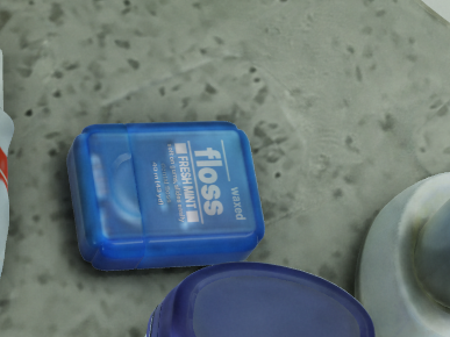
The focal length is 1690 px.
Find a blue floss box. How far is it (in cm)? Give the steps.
Location: (147, 223)
Endpoints: (72, 199), (258, 188)
Size in pixels = √((258 - 72)² + (199 - 188)²) = 186 px
Actual size ≈ 5.3 cm
Distance from the camera = focal length × actual size / size in pixels = 1690 × 5.3 / 186 = 48.2 cm
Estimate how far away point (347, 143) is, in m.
0.518
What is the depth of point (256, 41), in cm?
52.3
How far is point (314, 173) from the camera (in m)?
0.510
